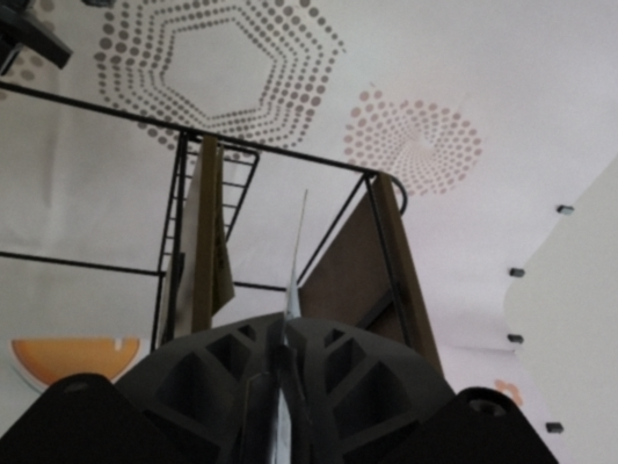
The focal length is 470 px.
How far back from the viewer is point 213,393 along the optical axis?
7.7 centimetres

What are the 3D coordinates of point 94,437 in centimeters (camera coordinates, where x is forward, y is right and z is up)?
(5.0, -2.3, -2.2)

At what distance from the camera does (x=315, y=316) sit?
17.20 inches

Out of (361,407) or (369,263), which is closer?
(361,407)

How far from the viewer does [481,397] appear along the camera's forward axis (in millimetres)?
63

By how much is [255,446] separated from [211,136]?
0.271 meters

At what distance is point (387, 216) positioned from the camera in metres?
0.337

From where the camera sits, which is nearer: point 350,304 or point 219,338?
point 219,338

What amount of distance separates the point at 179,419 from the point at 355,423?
0.029 meters

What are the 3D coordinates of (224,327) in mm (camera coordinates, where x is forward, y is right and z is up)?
(103, -19, -21)

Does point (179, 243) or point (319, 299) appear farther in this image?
point (319, 299)

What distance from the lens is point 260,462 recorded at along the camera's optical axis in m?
0.071

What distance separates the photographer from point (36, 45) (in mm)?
354

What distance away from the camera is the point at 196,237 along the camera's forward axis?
0.861 feet

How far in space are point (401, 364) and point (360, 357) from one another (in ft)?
0.037

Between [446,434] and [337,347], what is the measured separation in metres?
0.037

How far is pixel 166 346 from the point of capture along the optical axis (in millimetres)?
86
